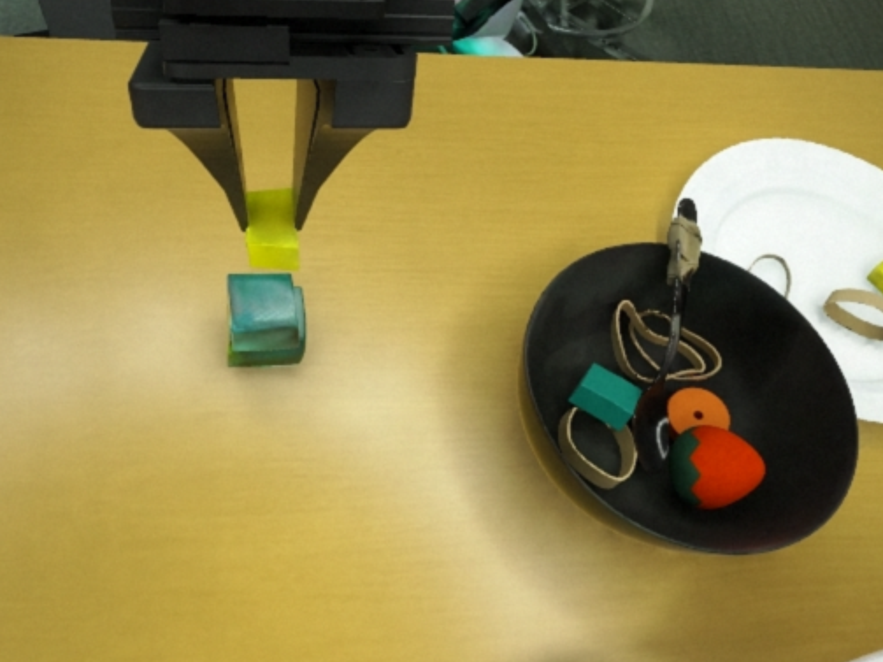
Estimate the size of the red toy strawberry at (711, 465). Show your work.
Real span ≈ 4.2 cm
Edges: (681, 496), (740, 437)
Span in the image = √((740 - 681)² + (496 - 437)²) = 83 px
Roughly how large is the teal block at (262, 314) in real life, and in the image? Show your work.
Real span ≈ 3.9 cm
Edges: (260, 274), (265, 349)
Span in the image = √((265 - 260)² + (349 - 274)²) = 75 px
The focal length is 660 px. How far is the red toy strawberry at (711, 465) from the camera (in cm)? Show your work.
Depth = focal length · real span / span in the image = 660 · 4.2 / 83 = 33.4 cm
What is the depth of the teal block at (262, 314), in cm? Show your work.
Depth = focal length · real span / span in the image = 660 · 3.9 / 75 = 34.3 cm
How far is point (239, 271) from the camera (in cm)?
40.6
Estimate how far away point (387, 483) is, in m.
0.357
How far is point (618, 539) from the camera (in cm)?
35.9
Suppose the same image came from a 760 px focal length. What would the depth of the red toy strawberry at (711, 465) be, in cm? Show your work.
Depth = focal length · real span / span in the image = 760 · 4.2 / 83 = 38.5 cm
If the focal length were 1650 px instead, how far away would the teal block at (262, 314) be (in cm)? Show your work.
Depth = focal length · real span / span in the image = 1650 · 3.9 / 75 = 85.8 cm
